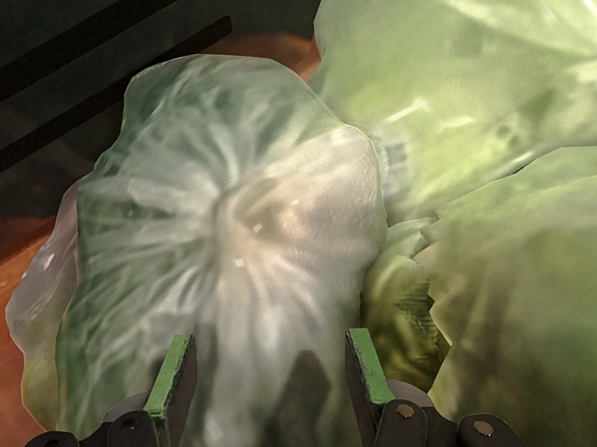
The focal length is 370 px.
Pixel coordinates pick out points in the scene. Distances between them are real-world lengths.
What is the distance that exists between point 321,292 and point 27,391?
253 mm

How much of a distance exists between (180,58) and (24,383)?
0.904 feet

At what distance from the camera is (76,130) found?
0.271 meters

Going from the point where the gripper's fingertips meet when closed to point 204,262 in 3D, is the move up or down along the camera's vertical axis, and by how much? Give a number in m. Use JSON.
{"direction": "up", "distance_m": 0.033}

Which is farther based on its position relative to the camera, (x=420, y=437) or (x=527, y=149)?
(x=527, y=149)

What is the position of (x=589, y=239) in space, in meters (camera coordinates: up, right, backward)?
(-0.004, 0.082, -0.109)

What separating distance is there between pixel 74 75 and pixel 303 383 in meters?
0.225

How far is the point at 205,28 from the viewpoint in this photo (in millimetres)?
265

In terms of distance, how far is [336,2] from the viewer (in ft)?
0.868

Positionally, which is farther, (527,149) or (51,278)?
(51,278)

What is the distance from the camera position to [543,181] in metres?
0.180

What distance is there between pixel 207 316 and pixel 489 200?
0.489ft

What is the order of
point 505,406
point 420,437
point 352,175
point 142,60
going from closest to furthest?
point 420,437 < point 505,406 < point 352,175 < point 142,60

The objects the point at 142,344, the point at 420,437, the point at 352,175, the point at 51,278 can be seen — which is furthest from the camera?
the point at 51,278

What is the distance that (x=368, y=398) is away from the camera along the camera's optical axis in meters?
0.112

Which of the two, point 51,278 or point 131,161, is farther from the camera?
point 51,278

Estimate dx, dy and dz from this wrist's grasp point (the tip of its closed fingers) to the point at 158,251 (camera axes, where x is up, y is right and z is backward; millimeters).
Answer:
(37, -58, -29)

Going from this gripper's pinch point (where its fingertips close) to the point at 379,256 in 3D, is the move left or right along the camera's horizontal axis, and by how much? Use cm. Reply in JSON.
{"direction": "right", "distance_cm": 5.7}

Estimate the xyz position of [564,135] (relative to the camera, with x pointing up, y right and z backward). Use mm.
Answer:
(45, 135, -195)

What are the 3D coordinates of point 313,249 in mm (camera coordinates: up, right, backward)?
(-13, 7, -181)

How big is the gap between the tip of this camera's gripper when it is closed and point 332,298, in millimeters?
43

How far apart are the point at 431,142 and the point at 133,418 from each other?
20.9 cm

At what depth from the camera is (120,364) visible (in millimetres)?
159

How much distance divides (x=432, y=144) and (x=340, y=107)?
63mm

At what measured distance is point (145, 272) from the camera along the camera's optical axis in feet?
0.587

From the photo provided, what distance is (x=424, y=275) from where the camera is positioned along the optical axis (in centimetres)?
18.0

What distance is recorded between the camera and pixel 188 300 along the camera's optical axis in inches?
6.48
